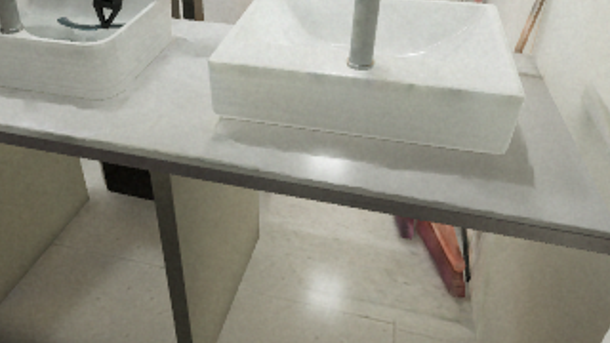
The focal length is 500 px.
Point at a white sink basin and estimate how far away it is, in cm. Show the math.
Location: (279, 58)
Opposite edges: (221, 43), (520, 83)
Span in the image = sqrt((520 - 221)^2 + (83 - 43)^2) = 302 px
Actual span ≈ 52.6 cm
Depth = focal length * actual span / span in the image = 500 * 52.6 / 302 = 87.1 cm
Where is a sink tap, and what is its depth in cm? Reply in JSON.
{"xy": [366, 35], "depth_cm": 83.9}
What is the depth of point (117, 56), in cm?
106.9
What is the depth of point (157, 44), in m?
1.257
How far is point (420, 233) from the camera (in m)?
1.755
